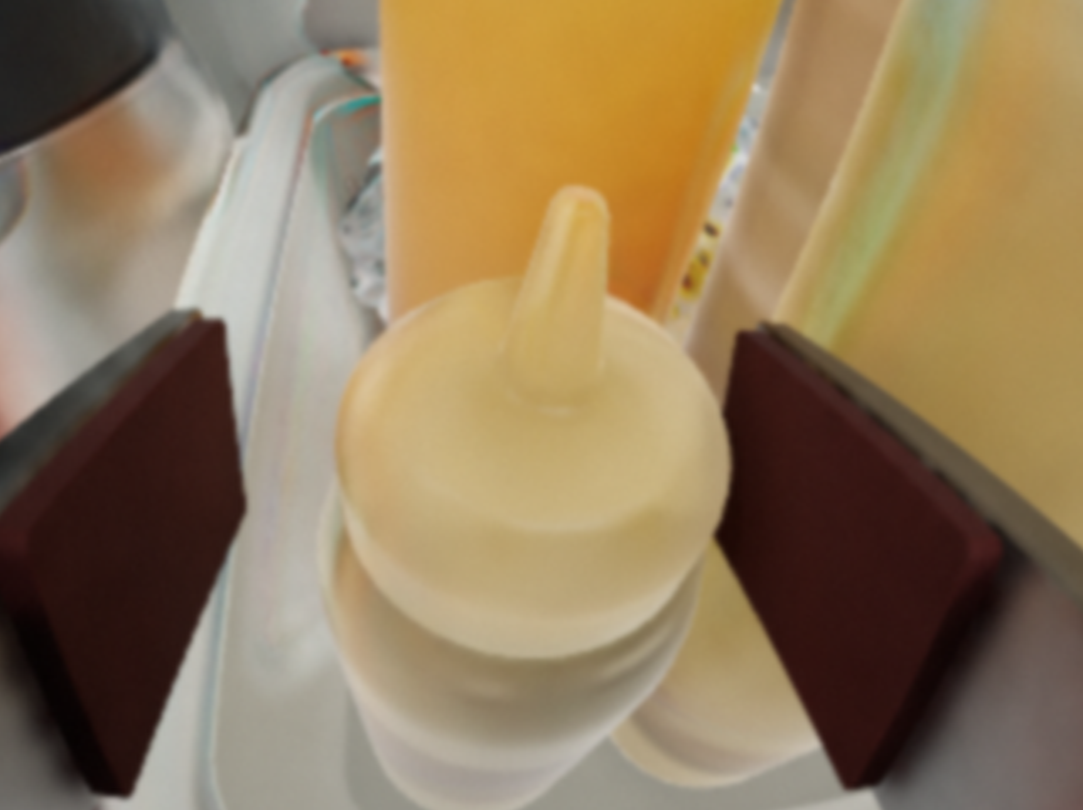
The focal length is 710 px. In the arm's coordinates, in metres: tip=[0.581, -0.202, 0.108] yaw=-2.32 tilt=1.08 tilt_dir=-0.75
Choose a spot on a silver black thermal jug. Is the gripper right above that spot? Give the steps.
Silver black thermal jug: pixel (18, 102)
Spot straight below the gripper: (463, 608)
Offset right in the image ~ -0.094 m
Offset up in the image ~ 0.082 m
Image right, in the arm's axes = (cos(yaw), sin(yaw)) = (cos(-2.32), sin(-2.32)) = (-0.681, -0.732)
Image up, in the arm's axes = (-sin(yaw), cos(yaw)) = (0.732, -0.681)
Move = offset right * image right + offset up * image up = -0.094 * (-0.681, -0.732) + 0.082 * (0.732, -0.681) = (0.124, 0.013) m
Target = tip + move = (0.581, -0.202) + (0.124, 0.013) = (0.705, -0.189) m
Distance to move = sqrt(0.124**2 + 0.013**2) = 0.125 m
Lined up (within 0.02 m)? 0.125 >= 0.02, so no
